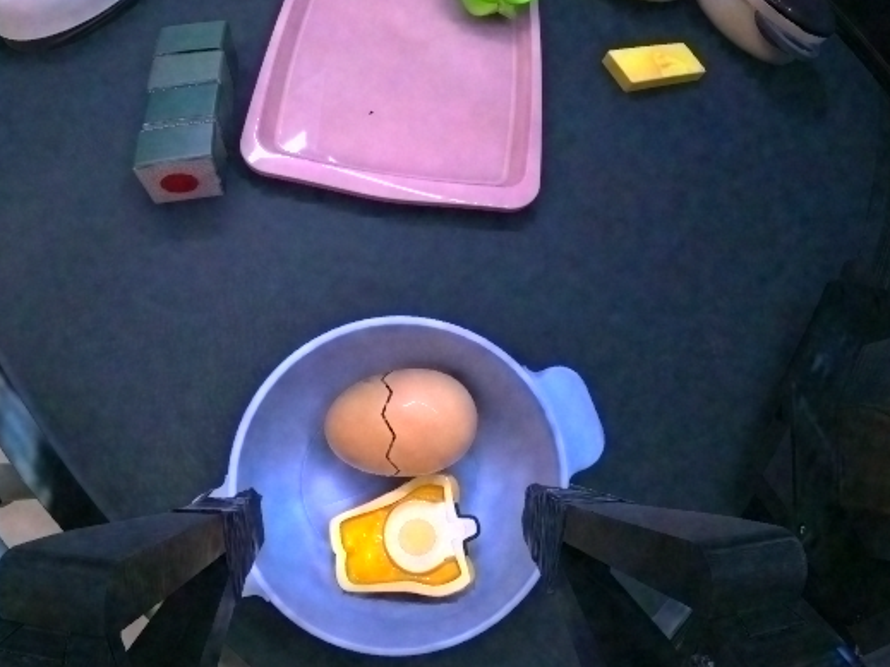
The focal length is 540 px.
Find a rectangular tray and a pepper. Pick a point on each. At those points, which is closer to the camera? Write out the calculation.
Rectangular tray: pixel (434, 127), depth ≈ 25.1 cm
Pepper: pixel (412, 534), depth ≈ 20.7 cm
Compare the depths: 20.7 < 25.1
Closer: pepper
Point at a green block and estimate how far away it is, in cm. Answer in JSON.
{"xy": [167, 107], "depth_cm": 20.8}
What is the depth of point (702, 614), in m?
0.061
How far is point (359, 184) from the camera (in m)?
0.235
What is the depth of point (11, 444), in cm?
22.6
